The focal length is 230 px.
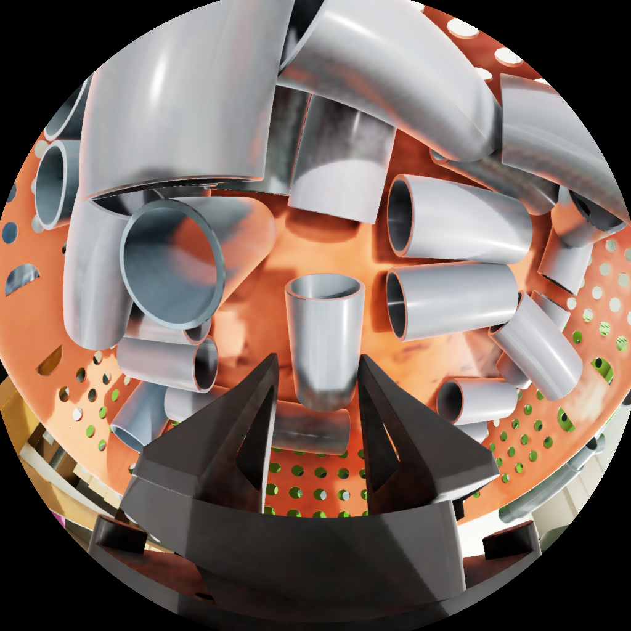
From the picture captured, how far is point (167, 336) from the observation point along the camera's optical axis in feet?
0.270

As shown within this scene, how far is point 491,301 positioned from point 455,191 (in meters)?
0.044

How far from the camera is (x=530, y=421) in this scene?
0.092 meters

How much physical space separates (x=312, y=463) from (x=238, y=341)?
3.54 inches

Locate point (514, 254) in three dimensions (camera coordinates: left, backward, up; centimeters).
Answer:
(-7.8, -6.2, 2.4)

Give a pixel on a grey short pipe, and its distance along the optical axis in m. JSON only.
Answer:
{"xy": [336, 312], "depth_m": 0.075}

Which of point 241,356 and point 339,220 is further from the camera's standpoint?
point 241,356

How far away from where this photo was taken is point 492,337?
0.088 metres

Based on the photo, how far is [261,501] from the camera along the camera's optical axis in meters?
0.070

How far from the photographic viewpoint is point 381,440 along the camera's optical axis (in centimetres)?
8.4

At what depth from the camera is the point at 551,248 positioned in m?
0.073

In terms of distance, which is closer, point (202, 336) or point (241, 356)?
point (202, 336)

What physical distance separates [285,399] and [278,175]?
12.5cm

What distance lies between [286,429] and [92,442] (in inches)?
4.72

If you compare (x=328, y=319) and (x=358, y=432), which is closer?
(x=328, y=319)

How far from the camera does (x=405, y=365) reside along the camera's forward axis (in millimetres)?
124

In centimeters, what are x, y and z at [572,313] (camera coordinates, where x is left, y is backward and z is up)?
(-15.8, -7.5, 0.1)

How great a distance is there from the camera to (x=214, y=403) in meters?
0.060
